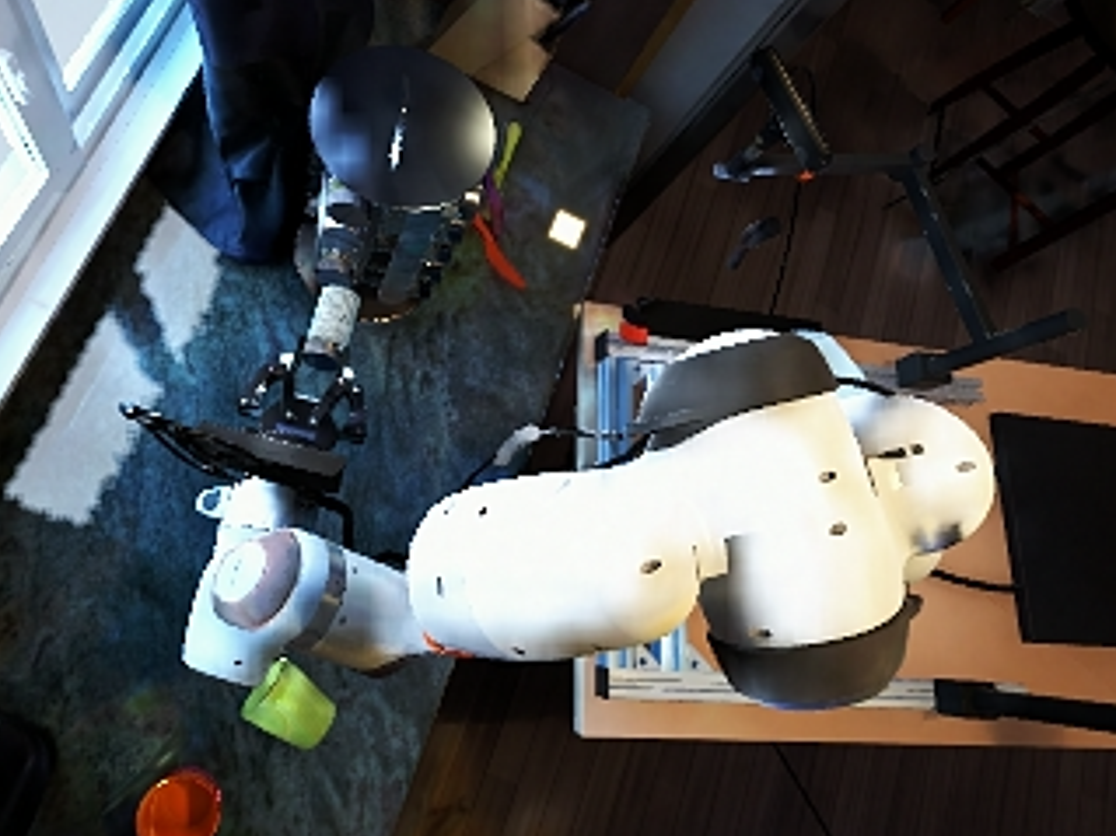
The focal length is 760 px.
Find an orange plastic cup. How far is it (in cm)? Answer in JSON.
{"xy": [190, 795], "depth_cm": 83.2}
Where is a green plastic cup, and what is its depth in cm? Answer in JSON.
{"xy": [306, 718], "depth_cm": 84.9}
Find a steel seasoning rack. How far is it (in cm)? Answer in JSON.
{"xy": [372, 134], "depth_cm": 73.7}
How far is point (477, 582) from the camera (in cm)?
42.9
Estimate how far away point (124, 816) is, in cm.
84.2
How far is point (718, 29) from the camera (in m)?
1.111
